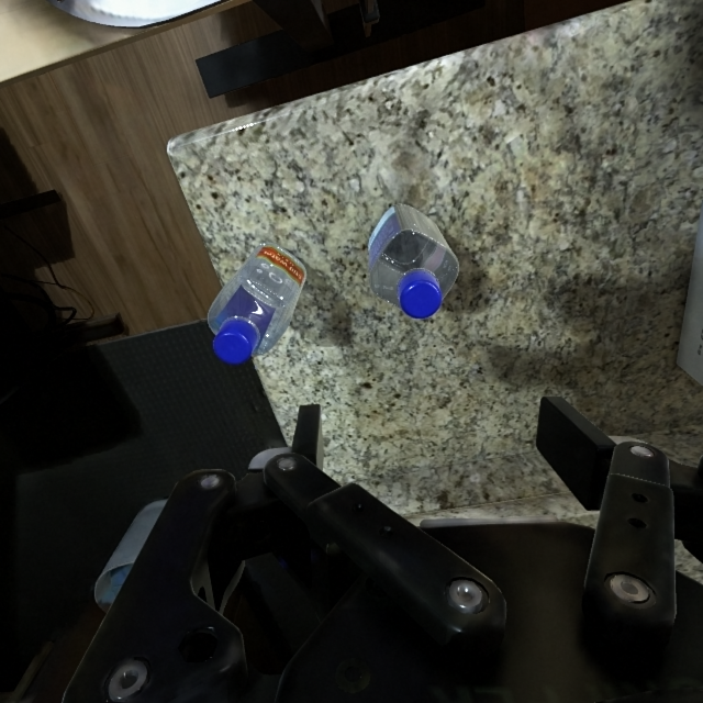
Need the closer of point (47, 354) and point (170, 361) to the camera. point (47, 354)
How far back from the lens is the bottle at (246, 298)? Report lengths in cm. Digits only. 35.9
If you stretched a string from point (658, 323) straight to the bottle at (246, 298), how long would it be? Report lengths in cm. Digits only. 46.6
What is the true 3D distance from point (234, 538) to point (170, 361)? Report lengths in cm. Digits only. 165.4
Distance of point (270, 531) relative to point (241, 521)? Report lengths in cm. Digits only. 0.8
